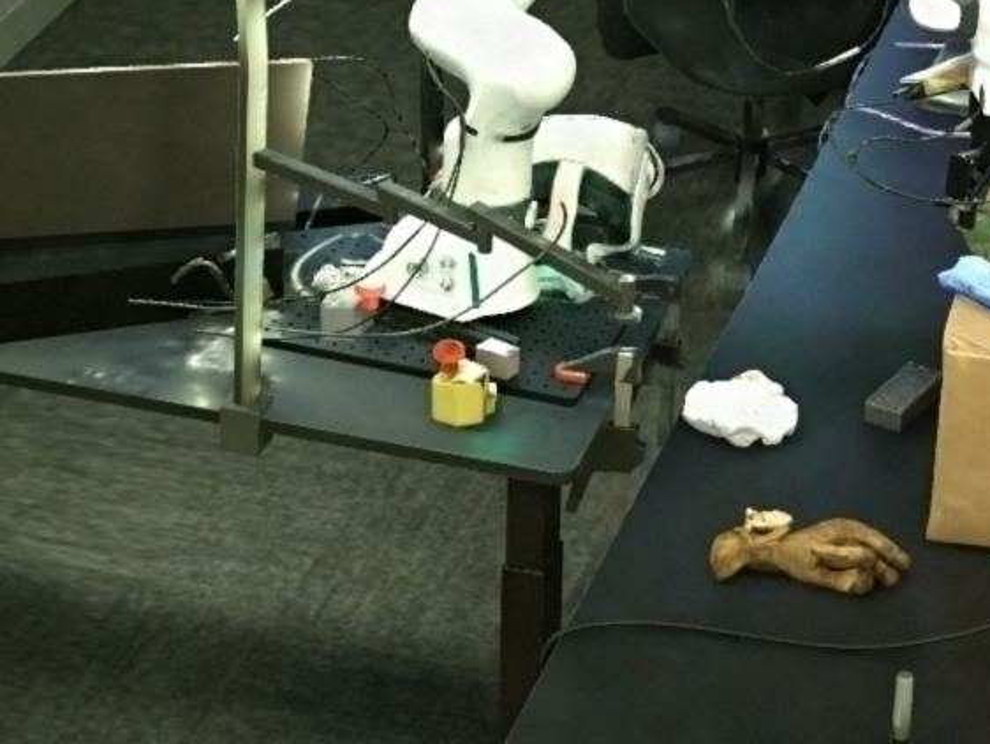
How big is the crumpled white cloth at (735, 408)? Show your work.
True size: about 14.5 cm
Endpoints: (683, 408), (797, 408)
Size in the image = 797 - 683 = 114 px
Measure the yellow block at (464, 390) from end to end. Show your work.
True size: about 9.5 cm
Endpoints: (464, 347), (464, 426)
Size in the image = 426 - 347 = 79 px
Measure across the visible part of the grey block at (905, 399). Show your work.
True size: about 6.1 cm
Endpoints: (889, 381), (919, 414)
Size in the image = sqrt((919 - 889)^2 + (414 - 381)^2) = 45 px
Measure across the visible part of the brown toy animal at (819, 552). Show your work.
True size: about 23.5 cm
Endpoints: (713, 542), (910, 561)
Size in the image = sqrt((910 - 713)^2 + (561 - 542)^2) = 198 px
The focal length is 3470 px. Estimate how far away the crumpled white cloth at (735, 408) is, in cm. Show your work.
Depth = focal length * true size / size in the image = 3470 * 14.5 / 114 = 441.4 cm
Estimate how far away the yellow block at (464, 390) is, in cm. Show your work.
Depth = focal length * true size / size in the image = 3470 * 9.5 / 79 = 417.3 cm
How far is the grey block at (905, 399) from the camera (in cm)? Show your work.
Depth = focal length * true size / size in the image = 3470 * 6.1 / 45 = 470.4 cm
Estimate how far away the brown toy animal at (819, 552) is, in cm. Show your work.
Depth = focal length * true size / size in the image = 3470 * 23.5 / 198 = 411.8 cm
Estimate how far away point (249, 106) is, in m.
4.011
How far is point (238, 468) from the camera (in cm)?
571.2
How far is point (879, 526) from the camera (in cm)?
421.4
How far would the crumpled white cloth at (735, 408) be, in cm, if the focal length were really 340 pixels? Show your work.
Depth = focal length * true size / size in the image = 340 * 14.5 / 114 = 43.2 cm
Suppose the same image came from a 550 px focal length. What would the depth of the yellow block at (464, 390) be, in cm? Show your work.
Depth = focal length * true size / size in the image = 550 * 9.5 / 79 = 66.1 cm
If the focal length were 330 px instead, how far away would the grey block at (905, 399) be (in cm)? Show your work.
Depth = focal length * true size / size in the image = 330 * 6.1 / 45 = 44.7 cm
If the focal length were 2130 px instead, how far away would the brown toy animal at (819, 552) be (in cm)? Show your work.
Depth = focal length * true size / size in the image = 2130 * 23.5 / 198 = 252.8 cm
